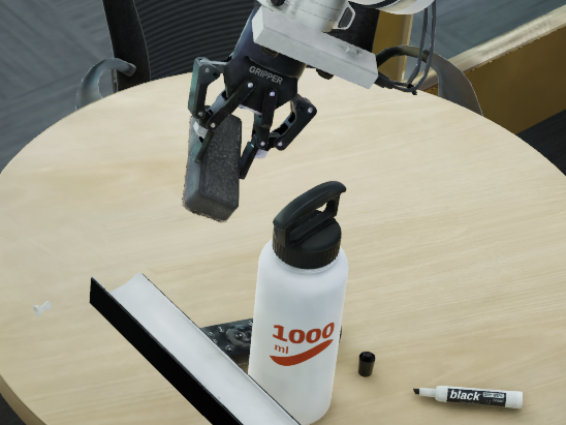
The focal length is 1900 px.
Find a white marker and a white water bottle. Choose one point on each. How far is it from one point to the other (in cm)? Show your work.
White marker: pixel (449, 396), depth ≈ 203.4 cm
White water bottle: pixel (302, 317), depth ≈ 189.0 cm
Difference across the image ≈ 18.2 cm
Depth difference = 203.4 - 189.0 = 14.4 cm
Straight-line distance = √(difference across the image² + depth difference²) = √(18.2² + 14.4²) = 23.2 cm
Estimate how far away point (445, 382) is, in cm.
206.8
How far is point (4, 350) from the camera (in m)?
2.042
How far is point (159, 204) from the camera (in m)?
2.251
